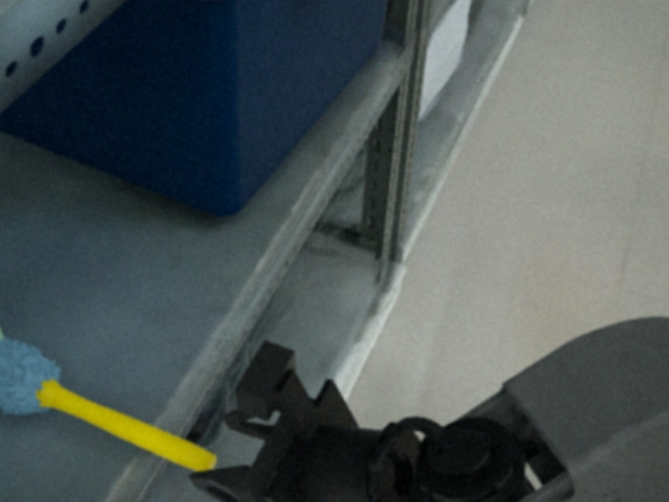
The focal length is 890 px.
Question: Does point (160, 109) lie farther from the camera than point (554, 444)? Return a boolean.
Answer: true

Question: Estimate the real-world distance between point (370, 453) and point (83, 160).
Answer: about 51.3 centimetres

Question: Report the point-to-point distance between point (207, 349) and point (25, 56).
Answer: about 42.6 centimetres

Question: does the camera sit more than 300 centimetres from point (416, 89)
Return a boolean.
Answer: false

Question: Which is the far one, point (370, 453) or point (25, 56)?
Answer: point (370, 453)

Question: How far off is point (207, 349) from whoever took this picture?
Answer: about 78.2 centimetres

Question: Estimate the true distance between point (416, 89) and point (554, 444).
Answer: about 80.0 centimetres

